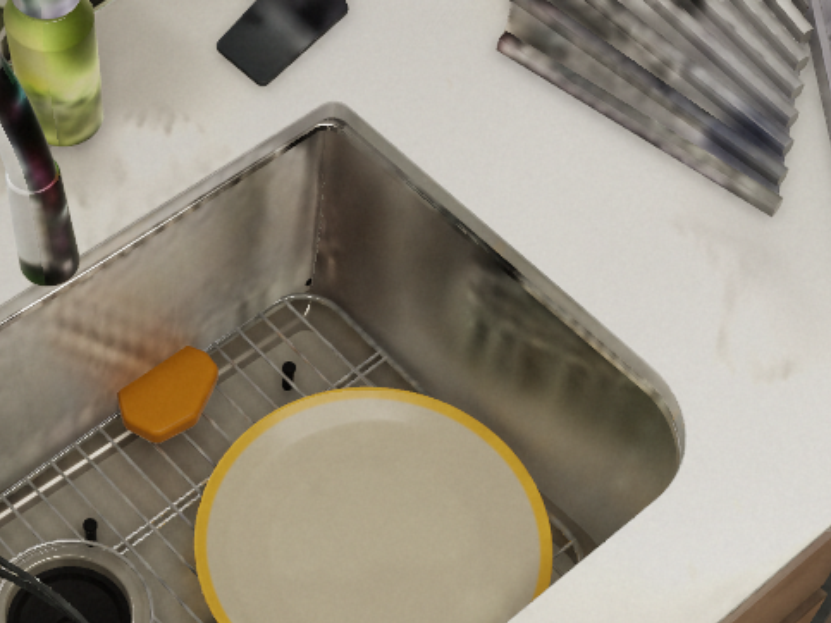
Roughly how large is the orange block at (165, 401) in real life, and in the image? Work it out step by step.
Real size: about 8.7 cm
Edges: (125, 428), (217, 368)
Apparent size = sqrt((217 - 125)^2 + (428 - 368)^2) = 110 px
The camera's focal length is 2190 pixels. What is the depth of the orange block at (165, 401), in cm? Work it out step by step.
Distance = focal length * real size / apparent size = 2190 * 8.7 / 110 = 173.2 cm
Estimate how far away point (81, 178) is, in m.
1.571
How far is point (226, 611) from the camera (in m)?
1.635
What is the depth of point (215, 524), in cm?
167.1
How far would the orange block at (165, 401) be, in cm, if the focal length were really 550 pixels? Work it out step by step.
Distance = focal length * real size / apparent size = 550 * 8.7 / 110 = 43.5 cm
